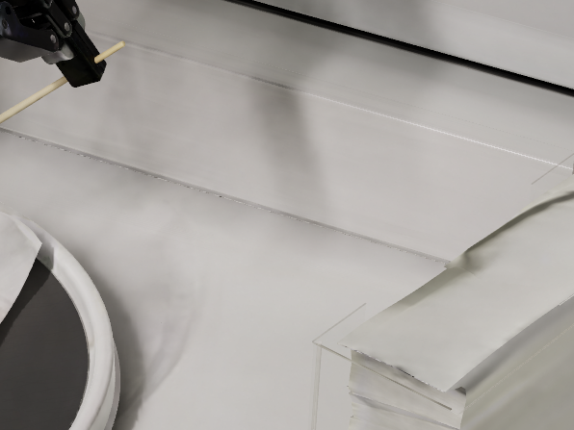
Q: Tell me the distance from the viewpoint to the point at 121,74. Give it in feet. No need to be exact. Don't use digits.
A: eight feet
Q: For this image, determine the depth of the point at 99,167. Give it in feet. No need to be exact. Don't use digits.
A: eight feet
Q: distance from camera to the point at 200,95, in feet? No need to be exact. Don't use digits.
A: eight feet
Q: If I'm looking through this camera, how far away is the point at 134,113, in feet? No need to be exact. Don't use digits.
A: eight feet
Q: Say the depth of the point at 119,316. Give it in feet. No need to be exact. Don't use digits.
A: seven feet
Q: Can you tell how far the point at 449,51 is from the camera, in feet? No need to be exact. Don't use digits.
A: eight feet
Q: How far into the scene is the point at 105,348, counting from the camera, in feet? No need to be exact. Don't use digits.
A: seven feet
